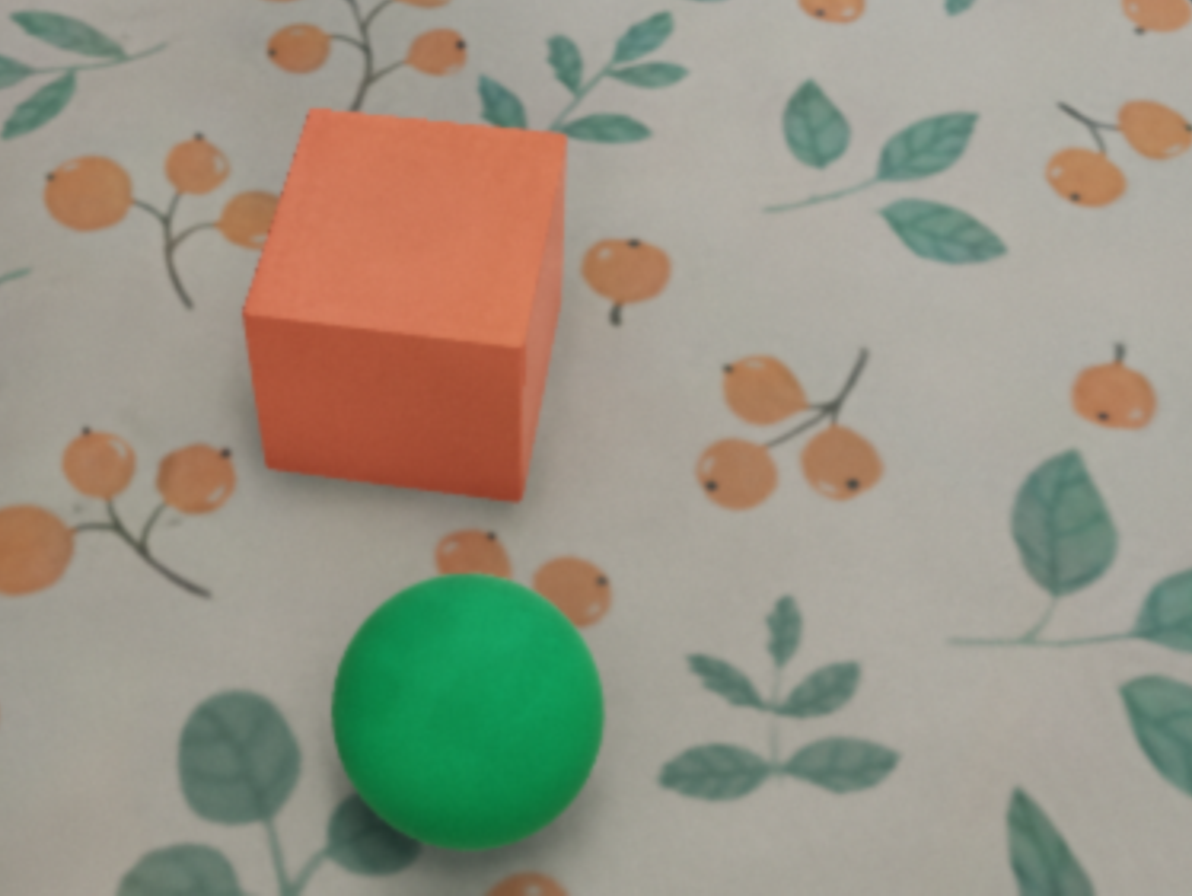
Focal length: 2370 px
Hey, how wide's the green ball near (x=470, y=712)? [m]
0.062 metres.
